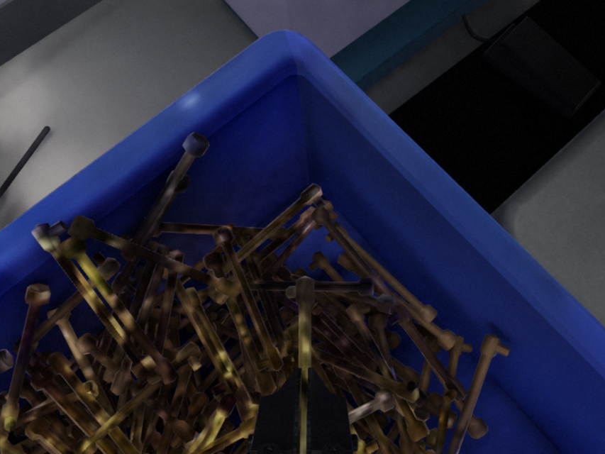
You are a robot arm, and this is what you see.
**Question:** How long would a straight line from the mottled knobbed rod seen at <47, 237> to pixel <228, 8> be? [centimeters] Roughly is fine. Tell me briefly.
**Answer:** ~96 centimetres

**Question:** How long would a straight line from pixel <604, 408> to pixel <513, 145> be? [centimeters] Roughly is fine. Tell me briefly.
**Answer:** ~77 centimetres

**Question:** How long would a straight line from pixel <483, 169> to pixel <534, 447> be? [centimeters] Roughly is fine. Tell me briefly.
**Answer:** ~66 centimetres

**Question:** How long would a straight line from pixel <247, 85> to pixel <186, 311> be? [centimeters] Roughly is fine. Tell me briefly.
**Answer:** ~13 centimetres

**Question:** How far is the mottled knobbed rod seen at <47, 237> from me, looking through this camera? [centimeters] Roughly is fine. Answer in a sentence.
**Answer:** The depth is 20 centimetres.

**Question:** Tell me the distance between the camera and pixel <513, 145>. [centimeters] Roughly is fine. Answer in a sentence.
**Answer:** Pixel <513, 145> sits about 88 centimetres away.

